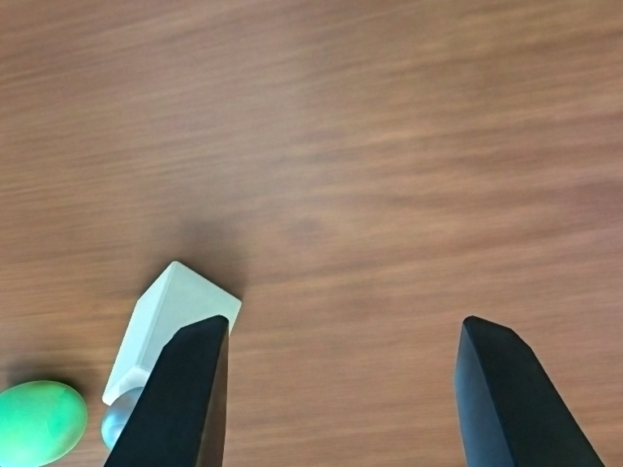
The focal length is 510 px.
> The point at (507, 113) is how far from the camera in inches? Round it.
7
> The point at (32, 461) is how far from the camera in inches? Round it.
10
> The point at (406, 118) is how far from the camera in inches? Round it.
7
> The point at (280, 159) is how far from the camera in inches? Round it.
7
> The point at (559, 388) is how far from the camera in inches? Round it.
10
